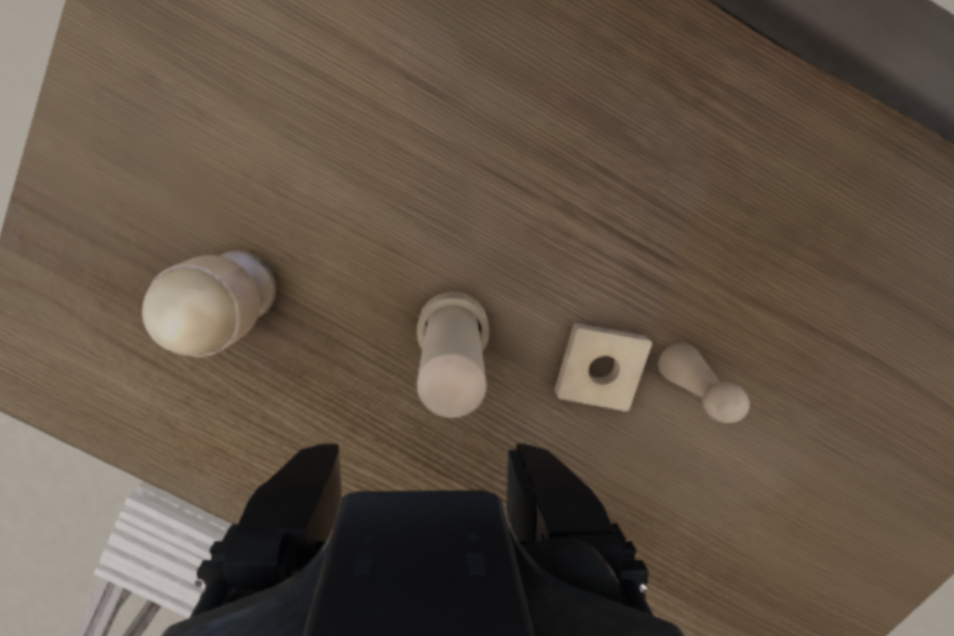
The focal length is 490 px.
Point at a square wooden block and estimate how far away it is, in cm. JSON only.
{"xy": [606, 344], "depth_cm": 28.0}
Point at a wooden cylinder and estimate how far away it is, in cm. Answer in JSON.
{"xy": [441, 381], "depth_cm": 20.6}
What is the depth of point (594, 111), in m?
0.258
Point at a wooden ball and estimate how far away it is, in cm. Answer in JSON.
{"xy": [200, 311], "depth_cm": 22.1}
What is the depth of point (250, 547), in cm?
10.7
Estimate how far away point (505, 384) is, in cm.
30.2
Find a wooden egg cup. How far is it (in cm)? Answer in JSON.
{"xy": [251, 295], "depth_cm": 25.1}
